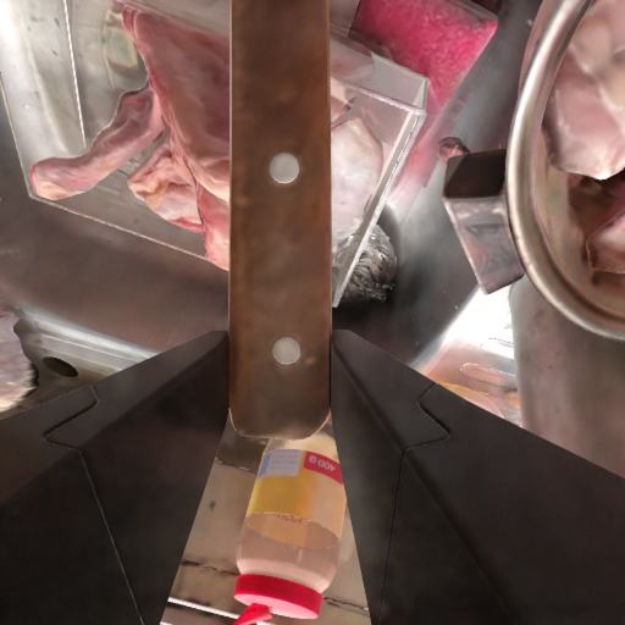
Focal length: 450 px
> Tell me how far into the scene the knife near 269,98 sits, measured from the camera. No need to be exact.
About 0.08 metres
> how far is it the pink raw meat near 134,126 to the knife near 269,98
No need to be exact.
About 0.31 metres
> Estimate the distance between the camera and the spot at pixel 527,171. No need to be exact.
About 0.13 metres
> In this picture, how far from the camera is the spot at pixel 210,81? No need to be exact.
About 0.23 metres
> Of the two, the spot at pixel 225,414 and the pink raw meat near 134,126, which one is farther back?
The pink raw meat near 134,126
